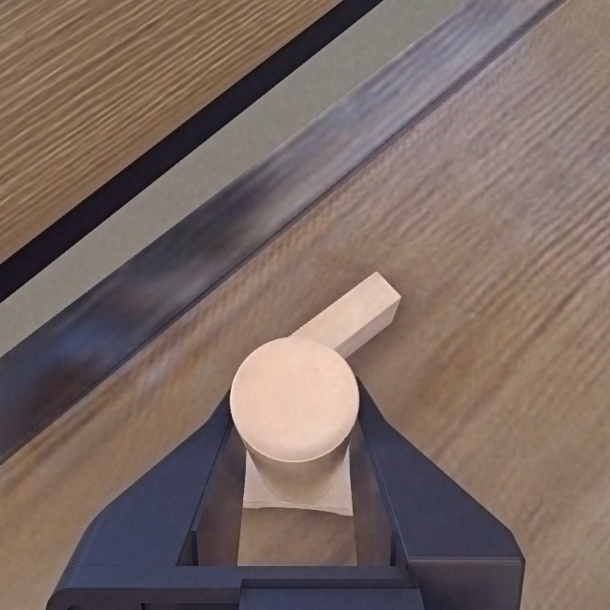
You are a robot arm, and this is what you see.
The gap from the gripper tips to the wooden block located at (337, 321) is around 72 millimetres.
